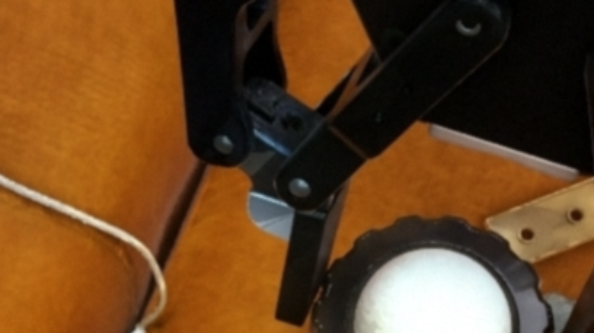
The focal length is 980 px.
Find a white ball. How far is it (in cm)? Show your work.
Location: (436, 332)
Edges: (354, 327), (511, 327)
Size in the image = 511 - 354 = 157 px
Actual size ≈ 3.6 cm
Depth = focal length · actual size / size in the image = 980 · 3.6 / 157 = 22.5 cm
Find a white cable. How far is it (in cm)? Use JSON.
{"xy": [156, 271], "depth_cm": 64.4}
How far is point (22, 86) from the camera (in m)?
0.582
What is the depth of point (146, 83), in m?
0.620
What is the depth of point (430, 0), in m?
0.171
